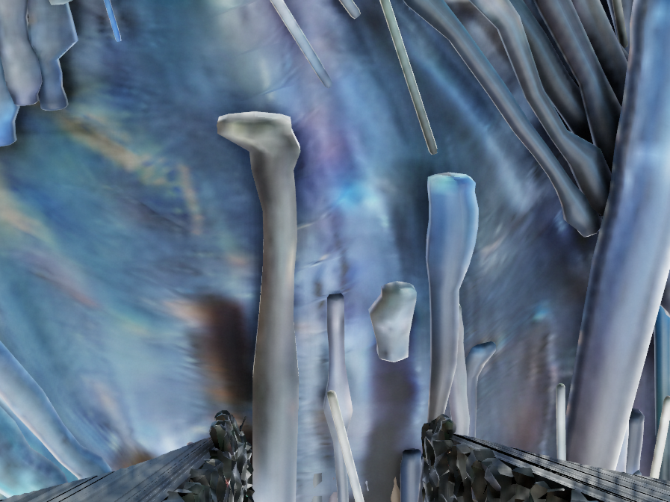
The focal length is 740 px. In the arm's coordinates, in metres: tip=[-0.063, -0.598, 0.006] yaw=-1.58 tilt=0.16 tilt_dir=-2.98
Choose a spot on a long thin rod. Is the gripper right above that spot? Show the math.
Long thin rod: at (271, 493)
Where the gripper would land: (322, 393)
Error right in the picture ≈ -0.008 m
Error up in the picture ≈ -0.009 m
Picture right, in the arm's axes = (cos(yaw), sin(yaw)) = (cos(-1.58), sin(-1.58)) = (-0.009, -1.000)
Picture up, in the arm's axes = (-sin(yaw), cos(yaw)) = (1.000, -0.009)
Move = error right * picture right + error up * picture up = -0.008 * (-0.009, -1.000) + (-0.009) * (1.000, -0.009) = (-0.009, 0.008) m
New position = tip + move = (-0.063, -0.598) + (-0.009, 0.008) = (-0.072, -0.590) m
Distance to move = sqrt((-0.009)^2 + 0.008^2) = 0.012 m
Lined up (within 0.02 m)? 0.012 < 0.02, so yes
